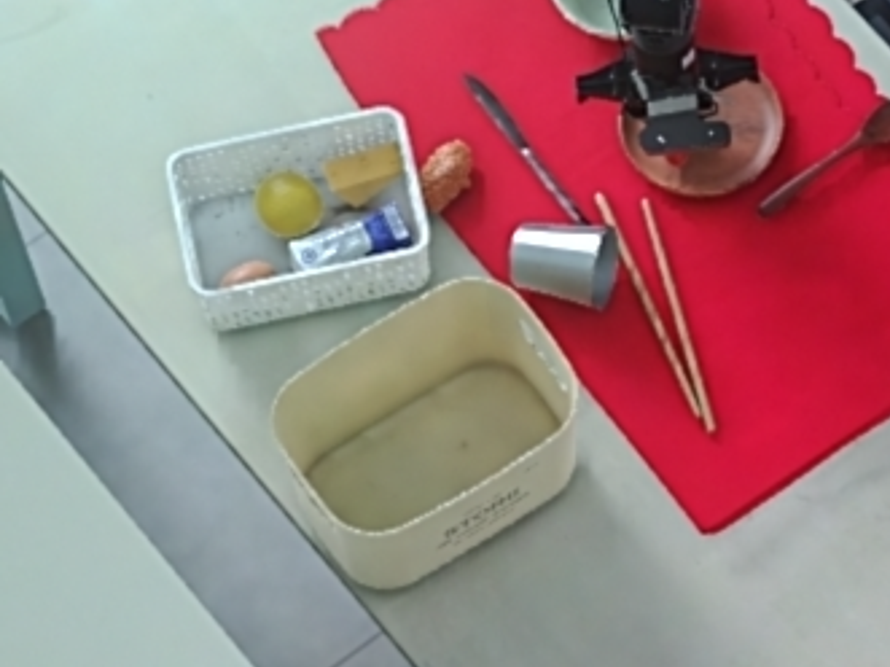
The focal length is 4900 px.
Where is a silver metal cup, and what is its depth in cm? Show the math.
Pixel: (595, 262)
Edge pixels: (563, 226), (563, 297)
Size in pixels = 297 - 226 = 71 px
True size: about 6.3 cm
Distance = focal length * true size / size in pixels = 4900 * 6.3 / 71 = 434.8 cm
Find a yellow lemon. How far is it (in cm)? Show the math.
Pixel: (286, 208)
Edge pixels: (256, 204), (321, 204)
Size in pixels = 321 - 256 = 65 px
True size: about 5.9 cm
Distance = focal length * true size / size in pixels = 4900 * 5.9 / 65 = 444.8 cm
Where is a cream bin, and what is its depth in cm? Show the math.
Pixel: (445, 461)
Edge pixels: (368, 328), (495, 532)
Size in pixels = sqrt((495 - 368)^2 + (532 - 328)^2) = 240 px
True size: about 20.9 cm
Distance = focal length * true size / size in pixels = 4900 * 20.9 / 240 = 426.7 cm
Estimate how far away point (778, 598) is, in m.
4.27
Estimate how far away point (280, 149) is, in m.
4.38
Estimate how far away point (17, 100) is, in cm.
447.3
